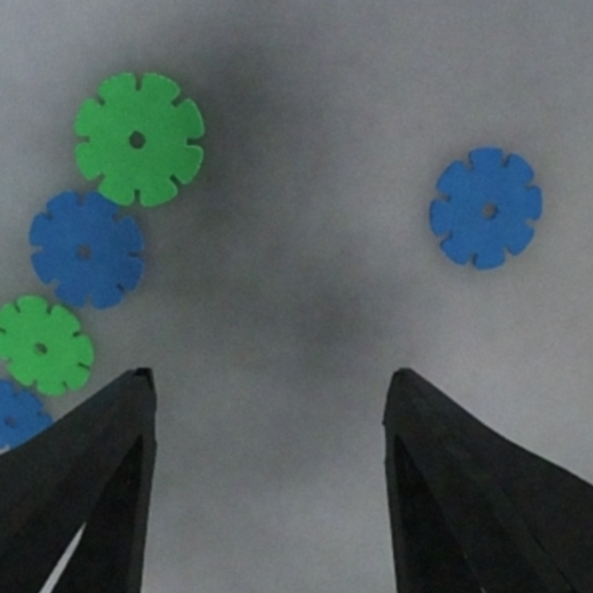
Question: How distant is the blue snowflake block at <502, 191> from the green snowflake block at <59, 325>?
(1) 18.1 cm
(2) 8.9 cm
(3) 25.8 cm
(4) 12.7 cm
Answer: 4

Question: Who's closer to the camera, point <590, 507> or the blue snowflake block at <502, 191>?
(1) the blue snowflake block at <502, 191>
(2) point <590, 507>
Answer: 2

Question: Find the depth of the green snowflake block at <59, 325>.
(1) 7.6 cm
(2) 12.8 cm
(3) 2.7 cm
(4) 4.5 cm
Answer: 2

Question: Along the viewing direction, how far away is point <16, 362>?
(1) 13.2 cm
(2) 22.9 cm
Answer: 1

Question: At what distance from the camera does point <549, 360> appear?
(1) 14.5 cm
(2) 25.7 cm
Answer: 1

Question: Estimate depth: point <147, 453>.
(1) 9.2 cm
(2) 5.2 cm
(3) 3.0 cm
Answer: 1

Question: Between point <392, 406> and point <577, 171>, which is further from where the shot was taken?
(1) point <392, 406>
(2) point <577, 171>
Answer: 2

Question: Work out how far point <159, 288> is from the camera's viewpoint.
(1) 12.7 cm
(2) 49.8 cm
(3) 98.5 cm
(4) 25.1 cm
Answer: 1

